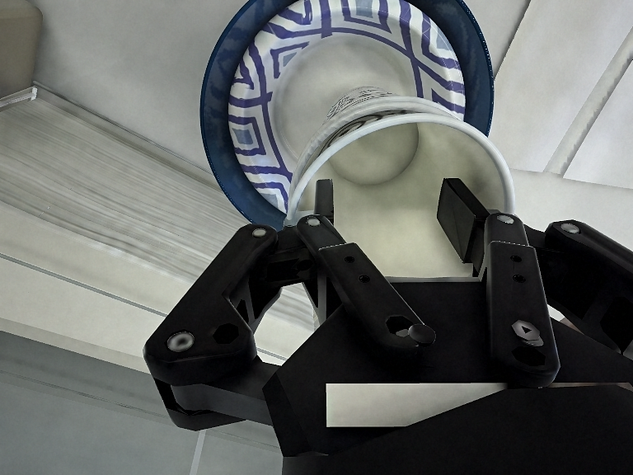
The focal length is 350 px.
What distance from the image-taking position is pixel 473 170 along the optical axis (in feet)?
0.49

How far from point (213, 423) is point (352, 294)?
0.153 ft

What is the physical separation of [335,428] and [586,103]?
1.071 ft

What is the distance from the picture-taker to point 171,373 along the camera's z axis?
2.96 inches

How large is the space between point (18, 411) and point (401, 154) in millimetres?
288

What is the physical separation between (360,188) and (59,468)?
250 mm

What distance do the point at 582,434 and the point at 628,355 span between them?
76mm

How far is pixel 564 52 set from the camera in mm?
252

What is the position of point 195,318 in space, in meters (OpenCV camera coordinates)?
(-0.029, 0.019, 0.084)

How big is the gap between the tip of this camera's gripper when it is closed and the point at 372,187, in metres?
0.07

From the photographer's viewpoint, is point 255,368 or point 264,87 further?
point 264,87

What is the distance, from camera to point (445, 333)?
82 millimetres

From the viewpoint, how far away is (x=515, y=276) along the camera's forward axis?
88mm

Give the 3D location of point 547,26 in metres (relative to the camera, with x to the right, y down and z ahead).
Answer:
(0.159, -0.145, 0.242)

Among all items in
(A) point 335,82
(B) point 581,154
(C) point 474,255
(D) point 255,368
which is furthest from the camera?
(B) point 581,154

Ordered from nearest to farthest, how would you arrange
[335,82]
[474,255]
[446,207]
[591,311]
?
[591,311]
[474,255]
[446,207]
[335,82]

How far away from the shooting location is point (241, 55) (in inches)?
8.09

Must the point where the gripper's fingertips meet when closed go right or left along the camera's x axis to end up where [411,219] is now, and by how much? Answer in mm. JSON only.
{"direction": "right", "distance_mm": 22}

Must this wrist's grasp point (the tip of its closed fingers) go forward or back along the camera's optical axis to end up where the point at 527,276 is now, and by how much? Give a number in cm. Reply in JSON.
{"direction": "back", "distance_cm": 8.0}

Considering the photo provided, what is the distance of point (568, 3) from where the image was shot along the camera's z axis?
235mm

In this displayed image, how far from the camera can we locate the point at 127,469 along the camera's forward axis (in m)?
0.23

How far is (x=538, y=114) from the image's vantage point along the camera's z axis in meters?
0.28

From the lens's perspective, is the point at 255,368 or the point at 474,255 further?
the point at 474,255

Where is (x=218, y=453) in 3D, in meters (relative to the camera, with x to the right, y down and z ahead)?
(-0.073, 0.161, 0.262)

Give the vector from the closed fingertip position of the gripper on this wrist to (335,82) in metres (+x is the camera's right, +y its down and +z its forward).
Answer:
(-0.020, -0.086, 0.073)

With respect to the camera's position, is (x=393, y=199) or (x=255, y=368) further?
(x=393, y=199)

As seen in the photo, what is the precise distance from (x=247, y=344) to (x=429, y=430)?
4.6 cm
